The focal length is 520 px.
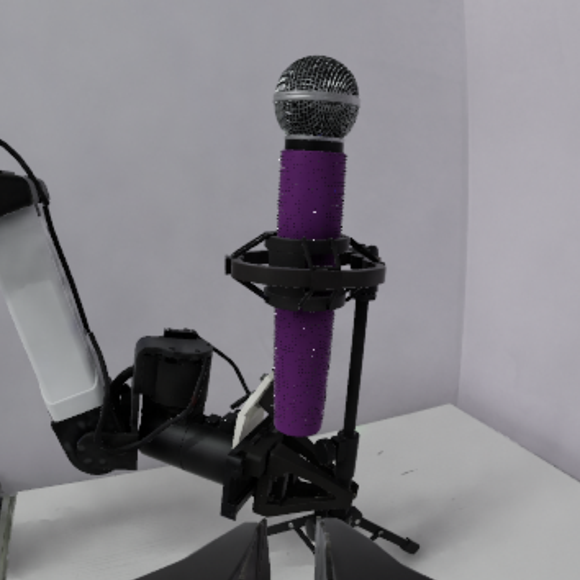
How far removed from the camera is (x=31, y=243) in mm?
380

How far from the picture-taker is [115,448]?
0.42 m

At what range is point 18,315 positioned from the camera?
0.39 metres

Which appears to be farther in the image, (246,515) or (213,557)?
(246,515)

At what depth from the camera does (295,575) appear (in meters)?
0.46

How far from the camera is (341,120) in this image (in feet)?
0.92

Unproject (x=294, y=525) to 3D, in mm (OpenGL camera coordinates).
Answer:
(3, -222, -458)

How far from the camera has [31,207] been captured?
374mm

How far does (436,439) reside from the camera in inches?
28.63

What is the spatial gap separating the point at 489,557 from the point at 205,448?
0.32 meters

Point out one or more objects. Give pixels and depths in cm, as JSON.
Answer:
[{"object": "purple glitter microphone", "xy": [315, 82], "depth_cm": 27.1}, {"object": "black microphone tripod stand", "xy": [287, 259], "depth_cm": 29.6}]

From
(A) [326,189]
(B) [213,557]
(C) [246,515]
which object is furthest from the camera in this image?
(C) [246,515]

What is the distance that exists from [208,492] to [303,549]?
0.17 metres

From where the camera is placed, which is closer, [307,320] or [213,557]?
[213,557]

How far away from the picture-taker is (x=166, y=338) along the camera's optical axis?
472 millimetres

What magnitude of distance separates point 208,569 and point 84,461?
420 millimetres

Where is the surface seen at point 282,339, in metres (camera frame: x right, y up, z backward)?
(-0.005, -0.031, -0.318)

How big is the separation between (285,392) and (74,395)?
20.0 cm
